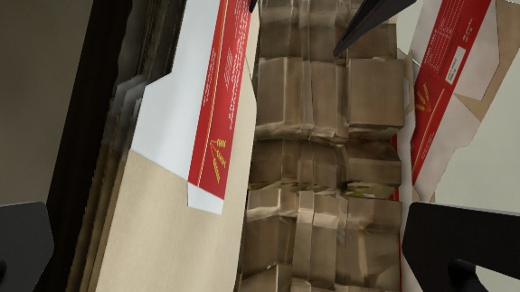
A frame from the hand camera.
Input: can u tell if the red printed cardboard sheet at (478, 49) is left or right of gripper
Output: Right
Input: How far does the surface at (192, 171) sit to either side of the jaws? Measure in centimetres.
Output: Left 2.1 centimetres
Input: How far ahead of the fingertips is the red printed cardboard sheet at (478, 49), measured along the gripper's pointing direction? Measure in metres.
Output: About 0.212 metres
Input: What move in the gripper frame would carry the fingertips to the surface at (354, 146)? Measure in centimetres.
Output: Right 19.1 centimetres / down 7.7 centimetres / forward 35.4 centimetres
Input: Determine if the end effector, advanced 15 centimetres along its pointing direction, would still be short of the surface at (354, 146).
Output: Yes
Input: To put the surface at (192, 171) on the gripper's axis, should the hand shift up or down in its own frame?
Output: Down
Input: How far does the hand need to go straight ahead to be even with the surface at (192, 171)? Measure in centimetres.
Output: About 8.4 centimetres
